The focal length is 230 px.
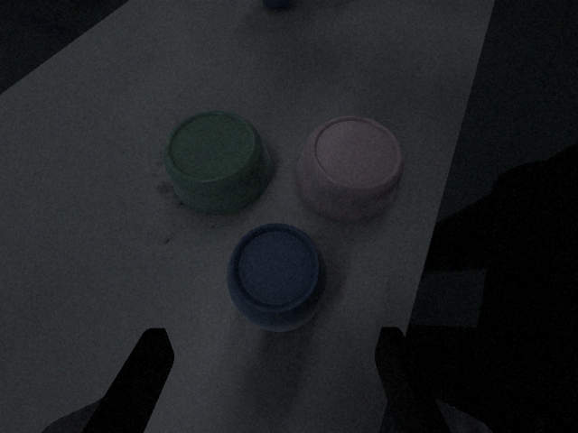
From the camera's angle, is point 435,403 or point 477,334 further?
point 477,334

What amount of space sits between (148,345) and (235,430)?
0.517 feet

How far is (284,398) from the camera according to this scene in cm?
18.9

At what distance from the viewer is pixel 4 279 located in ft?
0.737

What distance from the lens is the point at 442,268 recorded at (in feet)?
1.649

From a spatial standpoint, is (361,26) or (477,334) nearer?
(477,334)

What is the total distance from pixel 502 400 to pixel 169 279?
34.2cm

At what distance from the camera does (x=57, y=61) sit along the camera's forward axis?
1.139 feet

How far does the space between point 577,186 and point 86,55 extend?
633 millimetres

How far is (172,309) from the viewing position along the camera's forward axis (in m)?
0.214

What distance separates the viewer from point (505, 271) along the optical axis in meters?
0.244

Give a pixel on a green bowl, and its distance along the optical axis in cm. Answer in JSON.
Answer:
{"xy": [203, 178], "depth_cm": 21.3}

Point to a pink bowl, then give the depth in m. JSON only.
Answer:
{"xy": [340, 176], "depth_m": 0.216}

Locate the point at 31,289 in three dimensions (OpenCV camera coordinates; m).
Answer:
(-0.247, 0.070, 0.221)

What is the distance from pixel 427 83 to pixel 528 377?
13.79 inches

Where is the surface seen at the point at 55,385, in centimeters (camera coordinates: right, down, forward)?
(-19.4, 14.0, 19.2)

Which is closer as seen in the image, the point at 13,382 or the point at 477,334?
the point at 13,382

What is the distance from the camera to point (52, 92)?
322 mm

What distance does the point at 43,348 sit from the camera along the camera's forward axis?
0.202 m
